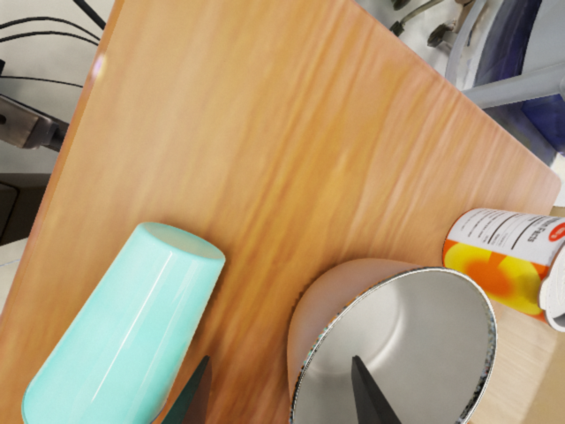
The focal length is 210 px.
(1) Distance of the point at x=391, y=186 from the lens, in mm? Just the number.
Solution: 142
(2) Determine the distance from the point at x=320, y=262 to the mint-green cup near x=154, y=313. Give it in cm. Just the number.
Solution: 9.3
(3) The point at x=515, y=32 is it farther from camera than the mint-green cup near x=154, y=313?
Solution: Yep
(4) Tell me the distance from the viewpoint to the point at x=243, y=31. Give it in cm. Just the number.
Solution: 10.4
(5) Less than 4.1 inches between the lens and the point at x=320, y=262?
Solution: Nope
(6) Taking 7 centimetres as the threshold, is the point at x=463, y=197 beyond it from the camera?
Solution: Yep
